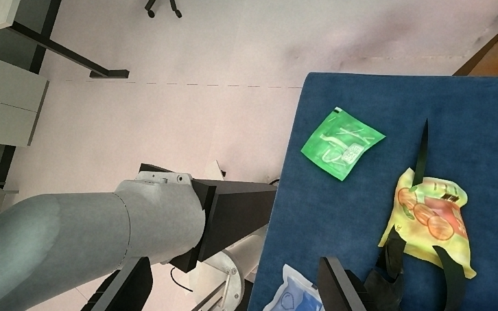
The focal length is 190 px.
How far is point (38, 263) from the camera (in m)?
0.17
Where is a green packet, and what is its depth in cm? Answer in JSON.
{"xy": [340, 157], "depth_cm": 29.6}
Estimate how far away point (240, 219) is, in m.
0.52
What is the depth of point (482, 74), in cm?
47.3
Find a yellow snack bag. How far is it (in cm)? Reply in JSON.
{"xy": [421, 225], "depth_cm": 23.4}
